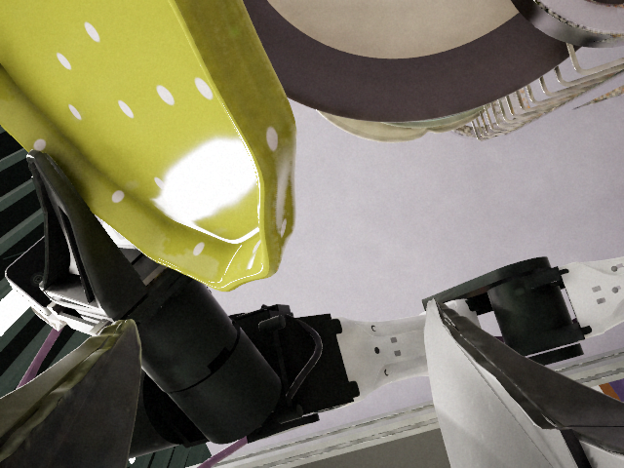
Tell me which of the spot at column 172, row 276 and the spot at column 205, row 82 sits nearer to the lens.
The spot at column 205, row 82

Along the viewing direction, how far away is the spot at column 139, row 92? Report lengths in cm.
21.2 centimetres

Which is nearer in depth, the spot at column 243, row 248 or the spot at column 319, row 408?
The spot at column 243, row 248

Report the depth value at the spot at column 585, row 303. Report lengths in cm.
53.6 centimetres

how far away is the spot at column 319, row 408 from the spot at column 243, row 248
Report lengths in cm.
22.7 centimetres

Distance of the spot at column 574, row 340 from the lens? Report lengths in cm.
53.3 centimetres

